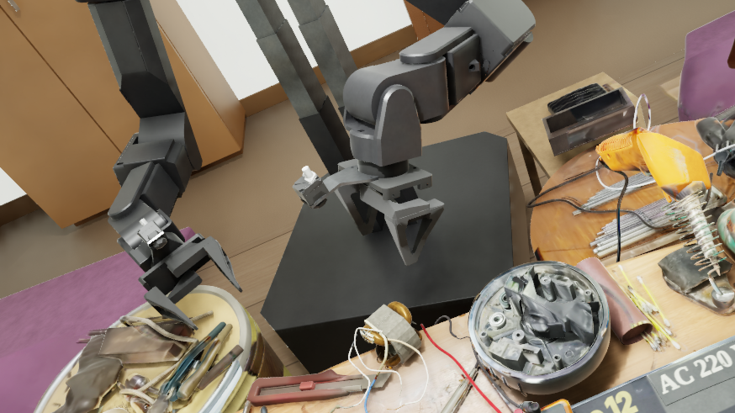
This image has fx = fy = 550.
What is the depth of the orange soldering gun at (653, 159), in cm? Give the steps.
True size ≈ 12.0 cm
Endpoints: (612, 136), (706, 190)
Size in the image = √((706 - 612)² + (190 - 136)²) = 108 px
Distance = focal length · true size / size in the image = 550 · 12.0 / 108 = 61.1 cm
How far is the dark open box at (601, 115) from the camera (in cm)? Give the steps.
True size ≈ 17.4 cm
Endpoints: (547, 137), (633, 103)
Size in the image = √((633 - 547)² + (137 - 103)²) = 92 px
Distance = focal length · true size / size in the image = 550 · 17.4 / 92 = 104.0 cm
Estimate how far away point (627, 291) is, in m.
0.637
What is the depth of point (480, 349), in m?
0.569
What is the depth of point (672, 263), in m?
0.622
